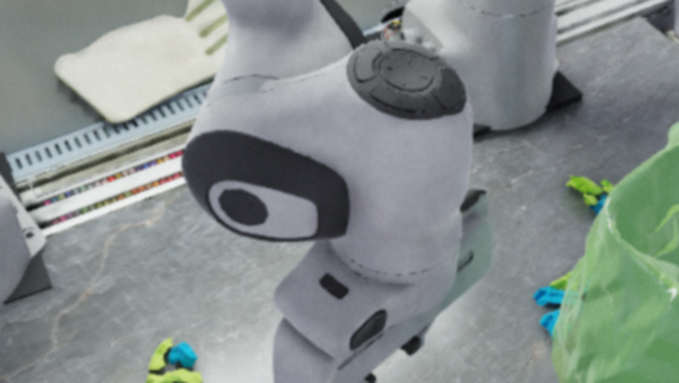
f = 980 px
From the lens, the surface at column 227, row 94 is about 605mm away.
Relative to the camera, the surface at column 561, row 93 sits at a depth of 1107mm.
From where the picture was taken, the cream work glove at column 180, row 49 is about 1154mm away.
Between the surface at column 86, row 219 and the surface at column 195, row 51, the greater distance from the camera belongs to the surface at column 195, row 51.
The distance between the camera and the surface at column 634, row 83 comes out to 1138mm.
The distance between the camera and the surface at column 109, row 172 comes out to 1035mm.
